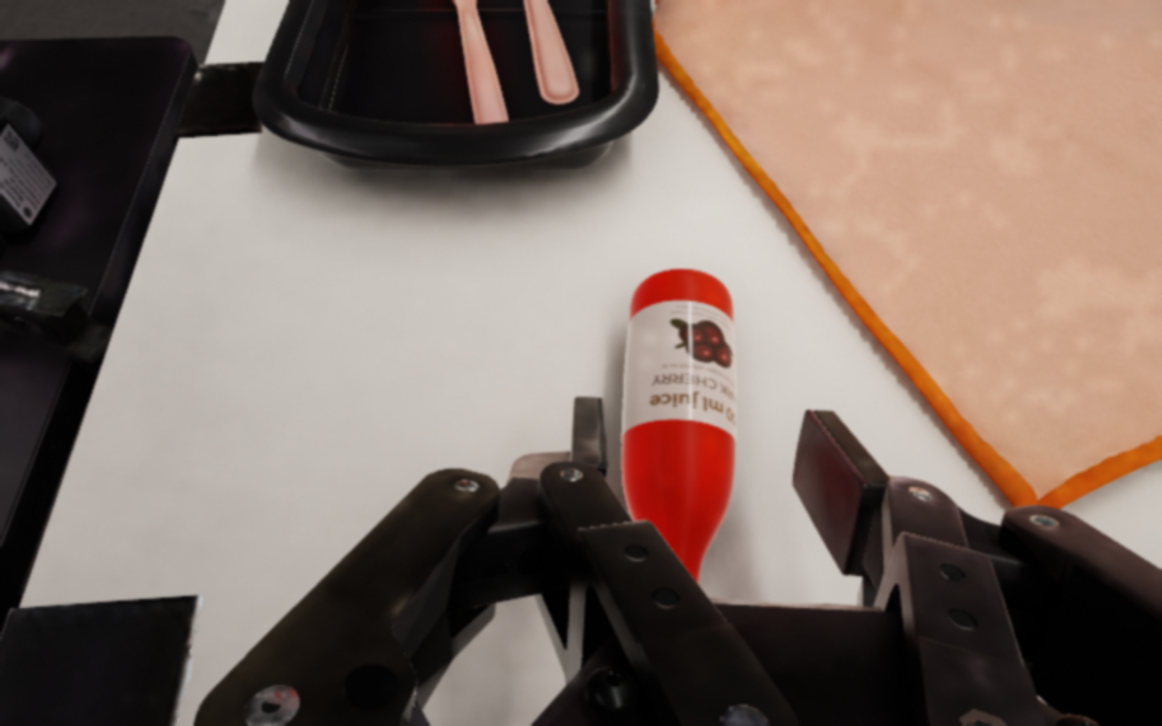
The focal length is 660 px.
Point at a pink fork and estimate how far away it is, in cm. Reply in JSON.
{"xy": [487, 106], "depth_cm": 27.5}
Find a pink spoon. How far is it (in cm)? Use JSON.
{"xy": [551, 55], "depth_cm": 29.5}
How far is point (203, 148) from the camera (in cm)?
27.5
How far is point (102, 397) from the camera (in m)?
0.214
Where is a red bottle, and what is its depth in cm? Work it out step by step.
Location: (689, 478)
Opposite edges: (622, 426), (736, 426)
Apparent size = 736 - 622 = 114 px
True size ≈ 3.2 cm
Depth = focal length × true size / apparent size = 660 × 3.2 / 114 = 18.5 cm
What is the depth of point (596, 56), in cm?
30.3
